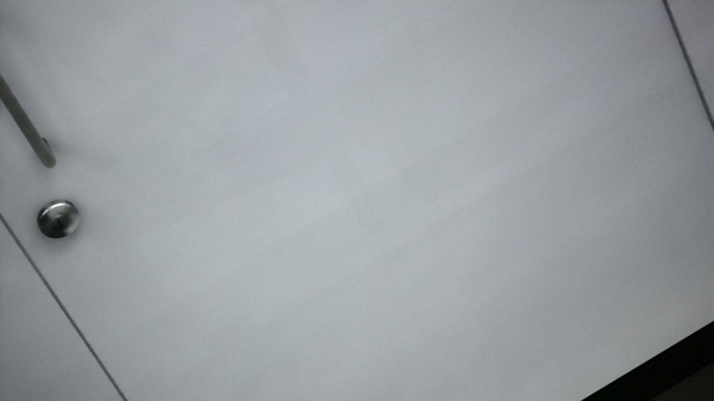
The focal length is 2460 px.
distance camera the spot at (113, 216)
Use centimeters.
Answer: 141
Depth estimate for the spot at (383, 170), please. Use centimeters.
Answer: 146
how far away is the spot at (506, 187) from the camera in this shot
Use centimeters.
Answer: 151
60 cm — is the spot at (86, 328) closer than that to the camera? Answer yes or no.
Answer: No
What is the depth value of the spot at (511, 226)? Use centimeters.
Answer: 152
